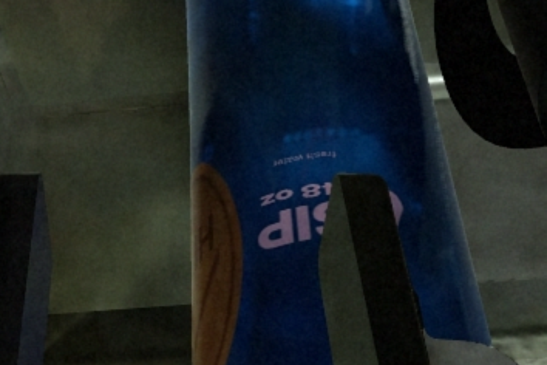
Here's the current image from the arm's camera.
**Question:** Which way must you shift to be aligned with the spot at pixel [431, 116]: left or right?
**Answer:** right

**Question:** What depth would a depth sensor at the camera report for the spot at pixel [312, 160]? Answer in meters. Number only.
**Answer:** 0.283

**Question:** Question for the scene: gripper goes 0.083 metres ahead in its facing direction — is the spot at pixel [431, 116] still beyond it? (yes/no)
**Answer:** Yes

